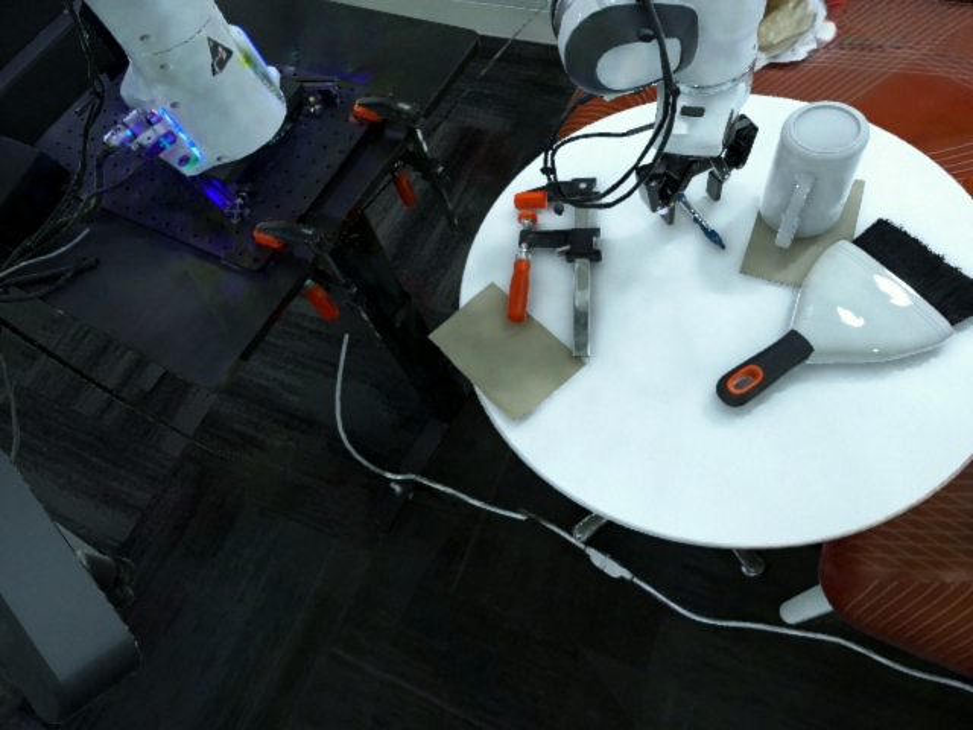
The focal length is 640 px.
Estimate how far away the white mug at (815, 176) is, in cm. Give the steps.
True size ≈ 8.7 cm
Opposite edges: (771, 159), (849, 189)
Size in pixels = sqrt((849 - 771)^2 + (189 - 159)^2) = 84 px
Distance from the camera = focal length * true size / size in pixels = 640 * 8.7 / 84 = 66.3 cm
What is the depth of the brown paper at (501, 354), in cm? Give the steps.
True size ≈ 10.8 cm
Opposite edges: (472, 383), (538, 320)
Size in pixels = sqrt((538 - 472)^2 + (383 - 320)^2) = 91 px
Distance from the camera = focal length * true size / size in pixels = 640 * 10.8 / 91 = 76.0 cm
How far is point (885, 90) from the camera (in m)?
1.16
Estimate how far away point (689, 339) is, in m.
0.72
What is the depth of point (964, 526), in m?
0.82
